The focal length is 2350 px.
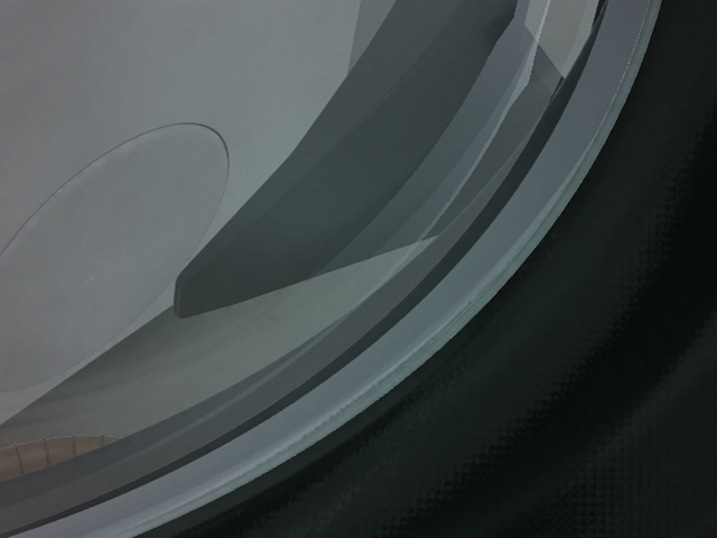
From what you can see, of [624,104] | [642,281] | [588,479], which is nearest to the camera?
[624,104]

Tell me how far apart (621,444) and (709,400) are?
0.055 ft

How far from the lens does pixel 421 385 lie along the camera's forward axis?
1.177 ft

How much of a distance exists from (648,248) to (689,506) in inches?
2.17

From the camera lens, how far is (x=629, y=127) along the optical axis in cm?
31.6

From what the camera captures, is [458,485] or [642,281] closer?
[642,281]

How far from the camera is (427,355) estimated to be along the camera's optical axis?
355 mm

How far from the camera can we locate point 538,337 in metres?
0.347

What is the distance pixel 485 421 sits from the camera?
14.19 inches

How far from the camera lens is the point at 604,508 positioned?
0.369 meters

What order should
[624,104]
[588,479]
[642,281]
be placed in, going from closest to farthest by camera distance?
1. [624,104]
2. [642,281]
3. [588,479]

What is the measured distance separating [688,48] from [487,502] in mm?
97

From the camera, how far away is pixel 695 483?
36.3 centimetres

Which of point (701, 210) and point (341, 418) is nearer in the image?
point (701, 210)

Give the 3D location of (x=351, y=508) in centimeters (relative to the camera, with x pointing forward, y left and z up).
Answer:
(37.6, 0.1, -3.8)

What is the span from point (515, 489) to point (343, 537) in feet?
0.101

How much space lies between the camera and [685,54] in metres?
0.303

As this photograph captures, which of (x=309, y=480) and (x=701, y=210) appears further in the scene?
(x=309, y=480)

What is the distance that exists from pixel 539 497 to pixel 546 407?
2.0cm

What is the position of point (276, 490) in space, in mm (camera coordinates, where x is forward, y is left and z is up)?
(377, 13, -35)

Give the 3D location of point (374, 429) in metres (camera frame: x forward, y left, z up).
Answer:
(0.366, -0.003, -0.025)

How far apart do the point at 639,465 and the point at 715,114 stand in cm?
7.3

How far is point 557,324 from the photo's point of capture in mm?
345
